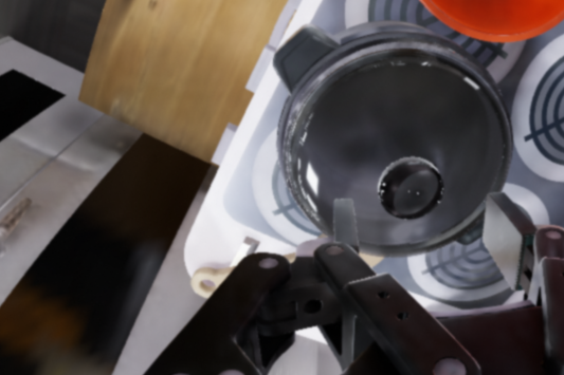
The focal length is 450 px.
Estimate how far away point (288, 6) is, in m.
0.377
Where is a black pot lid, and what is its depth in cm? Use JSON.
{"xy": [390, 138], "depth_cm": 20.1}
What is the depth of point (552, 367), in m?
0.065
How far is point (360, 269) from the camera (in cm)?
10.8
